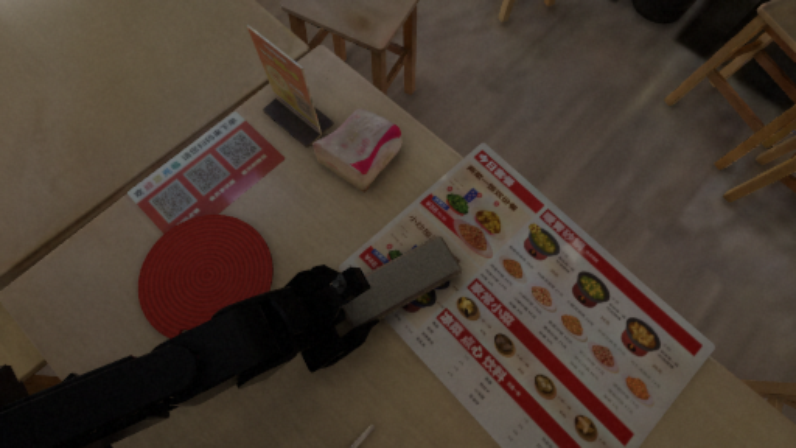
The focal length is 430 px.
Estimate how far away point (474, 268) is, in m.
0.600
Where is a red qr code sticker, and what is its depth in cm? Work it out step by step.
Position in the image: (195, 182)
Endpoints: (150, 219), (262, 135)
Span in pixels = √((262 - 150)² + (219 - 135)²) = 140 px
Physical span ≈ 20.0 cm
Distance from the camera = focal length · physical span / span in pixels = 430 · 20.0 / 140 = 61.4 cm
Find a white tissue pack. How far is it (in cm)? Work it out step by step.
Position in the image: (369, 154)
Endpoints: (335, 172), (380, 116)
Span in pixels = √((380 - 335)² + (172 - 116)²) = 72 px
Physical span ≈ 10.4 cm
Distance from the camera = focal length · physical span / span in pixels = 430 · 10.4 / 72 = 62.1 cm
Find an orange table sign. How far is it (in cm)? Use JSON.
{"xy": [294, 119], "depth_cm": 67.0}
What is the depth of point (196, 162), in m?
0.645
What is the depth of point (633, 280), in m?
0.601
